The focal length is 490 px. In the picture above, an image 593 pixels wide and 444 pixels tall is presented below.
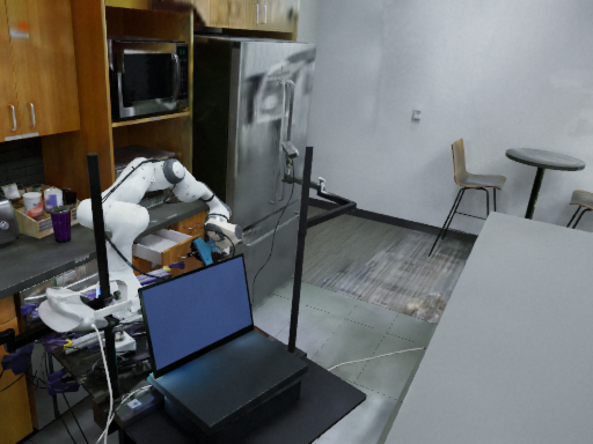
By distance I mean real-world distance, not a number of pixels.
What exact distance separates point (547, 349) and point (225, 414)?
1.106 meters

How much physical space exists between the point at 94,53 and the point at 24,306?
114.5cm

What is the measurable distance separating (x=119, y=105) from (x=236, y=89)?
2.024 ft

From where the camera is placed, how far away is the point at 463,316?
1.807 meters

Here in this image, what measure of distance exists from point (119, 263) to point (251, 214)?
4.440ft

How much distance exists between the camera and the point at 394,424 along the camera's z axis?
4.207 feet

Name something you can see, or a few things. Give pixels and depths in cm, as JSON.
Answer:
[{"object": "cabinet door", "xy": [35, 71], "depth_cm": 207.3}]

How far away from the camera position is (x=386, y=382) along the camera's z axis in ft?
9.322

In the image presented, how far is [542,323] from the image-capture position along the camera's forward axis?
5.925 ft

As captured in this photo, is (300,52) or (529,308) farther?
(300,52)

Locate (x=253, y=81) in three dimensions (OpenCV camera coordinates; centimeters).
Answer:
(-23.7, -76.8, 268.4)

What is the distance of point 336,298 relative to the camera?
368.1 cm

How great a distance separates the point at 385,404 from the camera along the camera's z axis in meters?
2.671

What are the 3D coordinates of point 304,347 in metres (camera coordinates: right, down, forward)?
(0.047, 0.788, 3.086)

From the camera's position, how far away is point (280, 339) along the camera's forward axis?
3.146m

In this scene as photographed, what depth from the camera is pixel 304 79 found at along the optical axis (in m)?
3.213

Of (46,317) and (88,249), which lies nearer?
(46,317)

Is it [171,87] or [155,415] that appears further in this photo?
[171,87]
